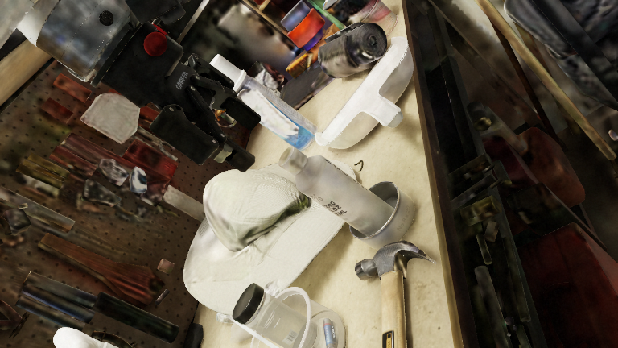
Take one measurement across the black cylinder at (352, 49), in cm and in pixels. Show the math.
Real size ≈ 9.5 cm
Edge pixels: (342, 29), (363, 70)
Size in the image = √((363 − 342)² + (70 − 29)²) = 46 px
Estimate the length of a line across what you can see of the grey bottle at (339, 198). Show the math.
Real size ≈ 4.9 cm
Edge pixels: (331, 211), (354, 179)
Size in the image = √((354 − 331)² + (211 − 179)²) = 39 px
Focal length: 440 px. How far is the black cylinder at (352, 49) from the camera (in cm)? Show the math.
Distance = focal length × real size ÷ size in the image = 440 × 9.5 ÷ 46 = 90.9 cm
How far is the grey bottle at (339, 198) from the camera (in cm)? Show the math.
Distance = focal length × real size ÷ size in the image = 440 × 4.9 ÷ 39 = 55.3 cm
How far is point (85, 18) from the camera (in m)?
0.372
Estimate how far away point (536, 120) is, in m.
1.481
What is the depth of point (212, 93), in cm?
47.4
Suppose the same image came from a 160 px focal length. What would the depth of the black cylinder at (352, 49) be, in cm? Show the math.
Distance = focal length × real size ÷ size in the image = 160 × 9.5 ÷ 46 = 33.0 cm
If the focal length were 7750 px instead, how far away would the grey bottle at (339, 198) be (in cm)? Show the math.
Distance = focal length × real size ÷ size in the image = 7750 × 4.9 ÷ 39 = 973.7 cm
